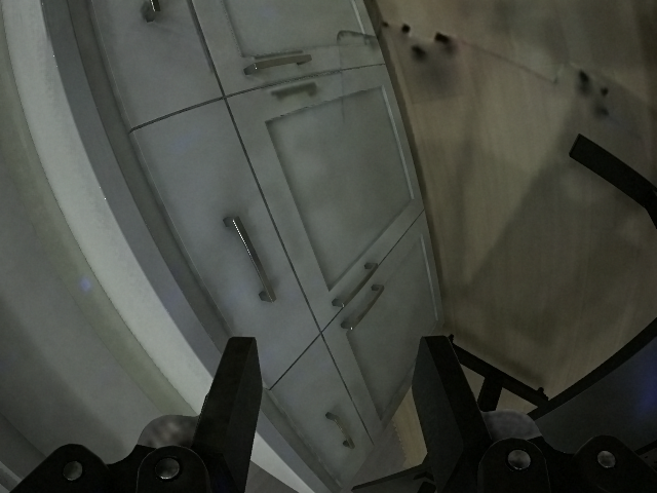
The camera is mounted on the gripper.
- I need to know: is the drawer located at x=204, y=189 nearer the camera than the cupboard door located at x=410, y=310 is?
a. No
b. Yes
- b.
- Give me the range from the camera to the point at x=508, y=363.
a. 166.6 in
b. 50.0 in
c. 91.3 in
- b.
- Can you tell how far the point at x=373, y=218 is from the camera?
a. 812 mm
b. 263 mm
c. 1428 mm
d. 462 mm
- a.
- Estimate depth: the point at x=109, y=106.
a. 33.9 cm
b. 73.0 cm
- a.
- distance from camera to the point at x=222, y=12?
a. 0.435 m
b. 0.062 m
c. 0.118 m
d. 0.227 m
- a.
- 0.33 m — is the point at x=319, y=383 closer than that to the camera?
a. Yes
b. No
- b.
